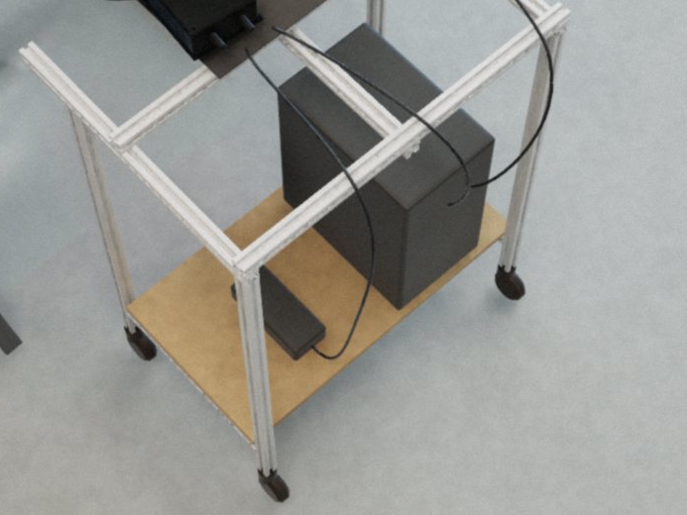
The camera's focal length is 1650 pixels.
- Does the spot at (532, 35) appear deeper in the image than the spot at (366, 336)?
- No.
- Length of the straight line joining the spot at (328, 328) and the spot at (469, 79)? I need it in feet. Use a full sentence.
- Measured point to point, the spot at (328, 328) and the spot at (469, 79) are 1.9 feet apart.
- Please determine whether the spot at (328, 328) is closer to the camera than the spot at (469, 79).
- No.
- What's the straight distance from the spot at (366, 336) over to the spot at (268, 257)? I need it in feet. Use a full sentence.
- A straight line from the spot at (366, 336) to the spot at (268, 257) would be 1.9 feet long.
